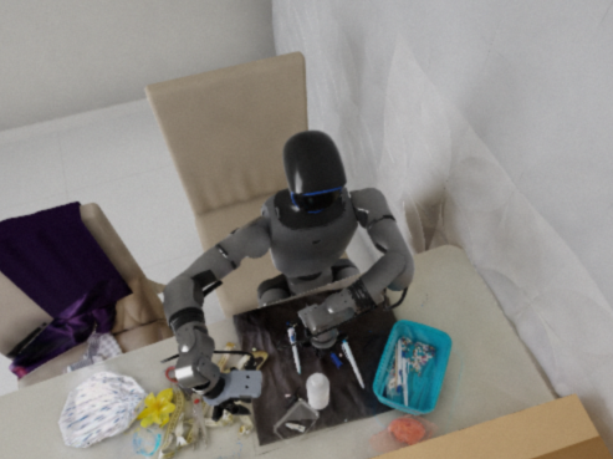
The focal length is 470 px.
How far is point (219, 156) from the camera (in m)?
1.578
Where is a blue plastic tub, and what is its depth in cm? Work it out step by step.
Location: (423, 399)
Opposite edges: (381, 357), (443, 377)
Apparent size = sqrt((443 - 381)^2 + (377 - 357)^2) = 65 px
Real size ≈ 14.9 cm
Distance from the camera = focal length * real size / apparent size = 470 * 14.9 / 65 = 107.7 cm
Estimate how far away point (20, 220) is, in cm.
107.0
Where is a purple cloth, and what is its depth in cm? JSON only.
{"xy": [25, 250], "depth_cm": 108.6}
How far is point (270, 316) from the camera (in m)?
1.219
